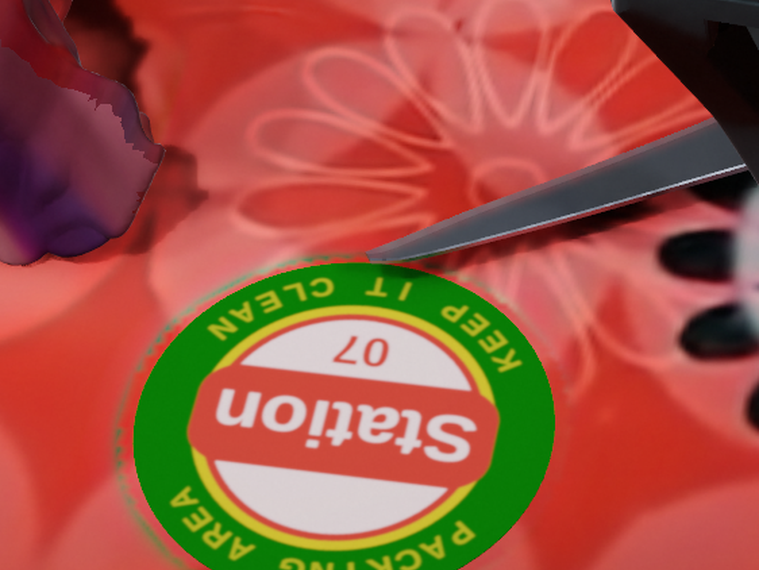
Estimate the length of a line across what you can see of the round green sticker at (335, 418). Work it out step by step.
Actual size: about 7.4 cm
Edge pixels: (135, 418), (555, 418)
Apparent size = 555 - 135 = 420 px
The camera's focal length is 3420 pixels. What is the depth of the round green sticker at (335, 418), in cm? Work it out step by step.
Distance = focal length * actual size / apparent size = 3420 * 7.4 / 420 = 60.3 cm
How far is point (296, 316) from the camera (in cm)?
61.8
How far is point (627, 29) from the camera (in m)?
0.662
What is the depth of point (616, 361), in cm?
60.6
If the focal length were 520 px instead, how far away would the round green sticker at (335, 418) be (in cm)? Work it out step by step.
Distance = focal length * actual size / apparent size = 520 * 7.4 / 420 = 9.2 cm
